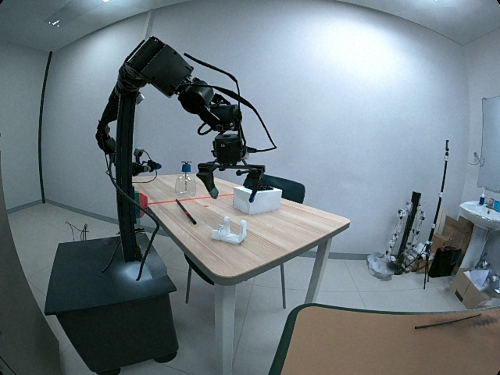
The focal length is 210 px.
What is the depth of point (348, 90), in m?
1.54
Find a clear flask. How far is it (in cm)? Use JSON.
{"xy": [186, 185], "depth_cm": 87.2}
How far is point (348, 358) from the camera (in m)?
0.18
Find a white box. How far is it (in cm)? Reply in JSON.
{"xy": [259, 203], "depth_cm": 76.5}
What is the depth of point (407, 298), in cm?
115.0
